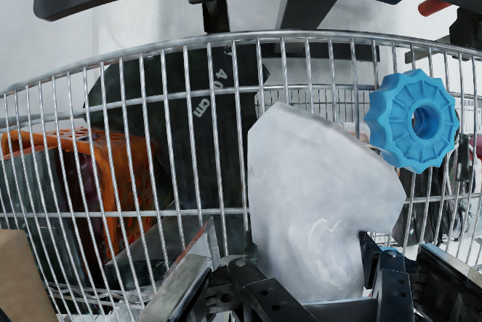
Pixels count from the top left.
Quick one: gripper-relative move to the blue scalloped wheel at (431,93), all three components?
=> Right by 10.8 cm, then up by 9.9 cm, then forward by 3.8 cm.
